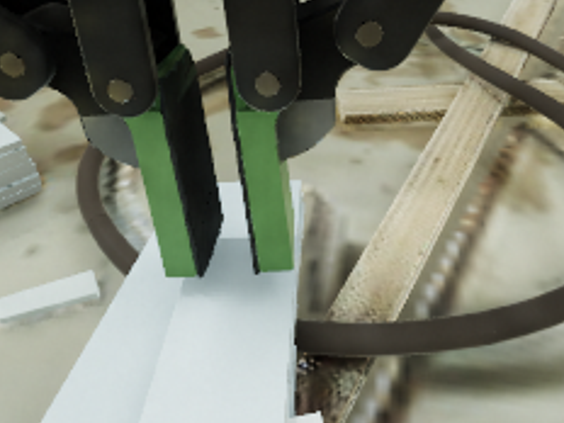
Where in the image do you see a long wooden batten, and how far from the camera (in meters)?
[460,134], 0.200 meters

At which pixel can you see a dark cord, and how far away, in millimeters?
(502, 324), 119 millimeters

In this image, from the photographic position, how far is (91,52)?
0.330ft

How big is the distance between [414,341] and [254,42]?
0.222 feet

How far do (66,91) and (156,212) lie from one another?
29 mm

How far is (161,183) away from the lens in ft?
0.382

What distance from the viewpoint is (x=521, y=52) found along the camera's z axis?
0.250 metres

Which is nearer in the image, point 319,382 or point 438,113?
point 319,382

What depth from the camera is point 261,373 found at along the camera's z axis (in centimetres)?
10.9

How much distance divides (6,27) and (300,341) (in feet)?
0.272

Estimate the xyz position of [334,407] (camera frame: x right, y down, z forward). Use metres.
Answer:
(0.011, 0.041, 0.121)

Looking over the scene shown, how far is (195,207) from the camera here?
12.4 cm

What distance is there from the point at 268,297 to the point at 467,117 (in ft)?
0.394

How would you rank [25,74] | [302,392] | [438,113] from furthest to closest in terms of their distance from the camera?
[438,113] > [302,392] > [25,74]

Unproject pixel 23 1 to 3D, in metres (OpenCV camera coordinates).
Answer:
(-0.053, -0.043, 0.119)

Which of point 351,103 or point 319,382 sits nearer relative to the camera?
point 319,382

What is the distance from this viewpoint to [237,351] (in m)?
0.114

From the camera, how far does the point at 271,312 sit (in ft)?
0.404

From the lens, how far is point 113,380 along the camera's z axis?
0.115 meters
